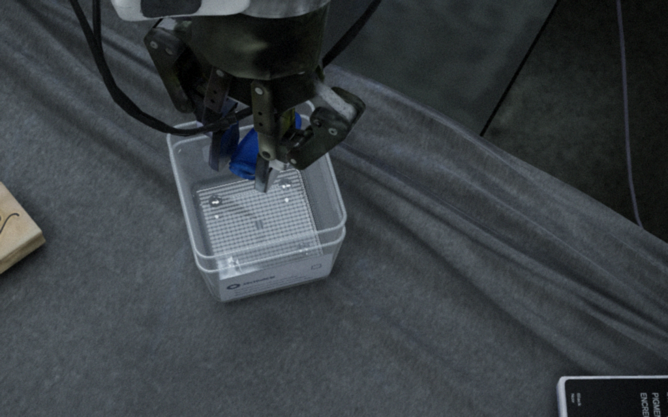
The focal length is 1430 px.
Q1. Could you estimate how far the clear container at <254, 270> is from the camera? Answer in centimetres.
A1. 94 centimeters.

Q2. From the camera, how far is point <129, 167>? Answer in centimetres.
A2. 105 centimeters.

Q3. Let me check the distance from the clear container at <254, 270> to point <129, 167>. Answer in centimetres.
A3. 16 centimeters.

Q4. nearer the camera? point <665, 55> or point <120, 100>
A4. Point <120, 100>.

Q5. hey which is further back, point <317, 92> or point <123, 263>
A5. Point <123, 263>.

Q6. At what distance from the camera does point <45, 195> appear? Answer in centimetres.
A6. 104 centimeters.

